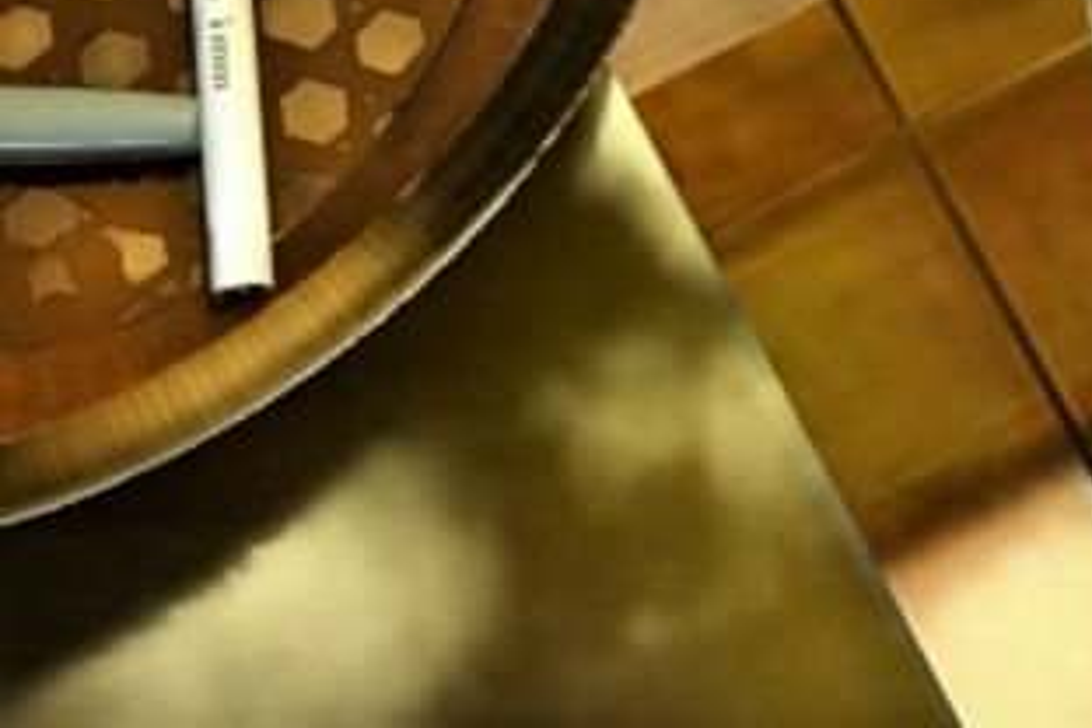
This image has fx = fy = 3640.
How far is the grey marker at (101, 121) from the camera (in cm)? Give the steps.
True size ≈ 1.0 cm
Edge pixels: (101, 88), (101, 160)
Size in pixels = 160 - 88 = 72 px
Distance from the camera = focal length · true size / size in pixels = 3640 · 1.0 / 72 = 50.6 cm
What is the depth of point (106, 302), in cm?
51.2
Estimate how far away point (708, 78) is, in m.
1.512
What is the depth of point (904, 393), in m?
1.465
